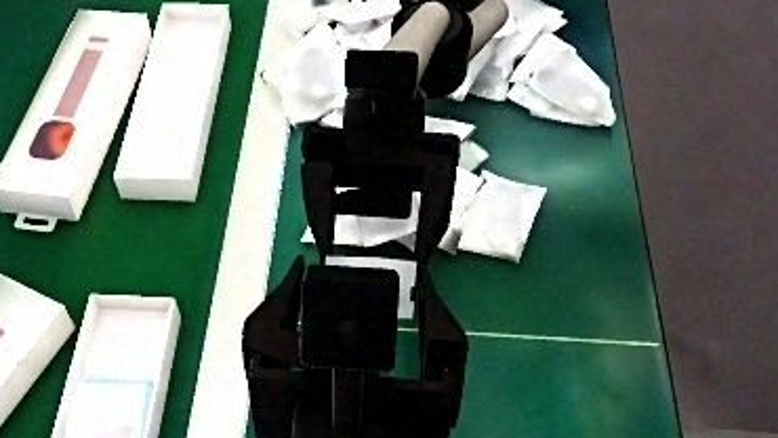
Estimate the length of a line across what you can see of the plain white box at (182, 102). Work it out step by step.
Actual size ≈ 7.7 cm
Edges: (137, 93), (214, 109)
Apparent size = √((214 − 137)² + (109 − 93)²) = 79 px
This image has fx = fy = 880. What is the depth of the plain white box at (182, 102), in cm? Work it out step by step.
Depth = focal length × actual size ÷ apparent size = 880 × 7.7 ÷ 79 = 85.8 cm
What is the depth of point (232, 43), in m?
0.914
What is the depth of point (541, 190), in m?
0.757
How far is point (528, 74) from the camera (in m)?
0.817
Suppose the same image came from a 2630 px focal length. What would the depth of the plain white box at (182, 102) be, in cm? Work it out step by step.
Depth = focal length × actual size ÷ apparent size = 2630 × 7.7 ÷ 79 = 256.3 cm
